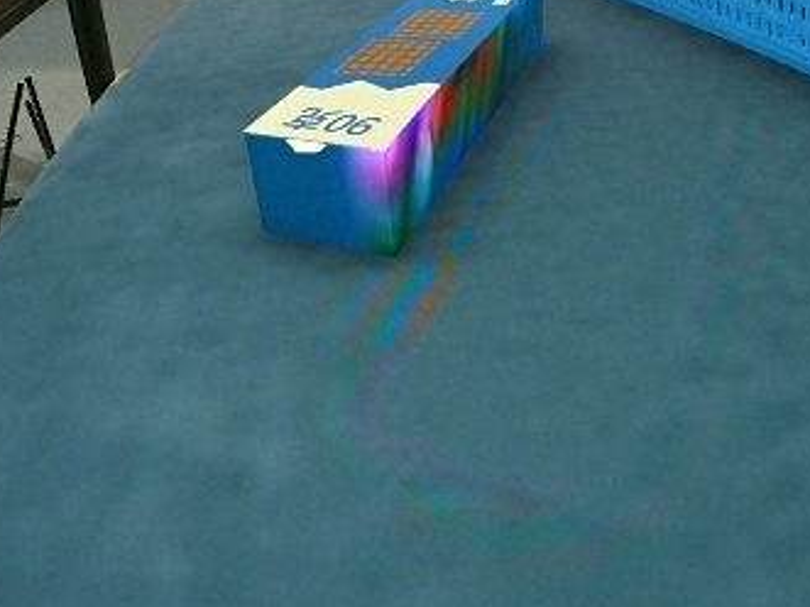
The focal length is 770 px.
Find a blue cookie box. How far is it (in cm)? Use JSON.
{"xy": [331, 182], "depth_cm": 24.9}
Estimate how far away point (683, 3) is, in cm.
45.1
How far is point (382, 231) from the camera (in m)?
0.254
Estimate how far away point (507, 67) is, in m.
0.362
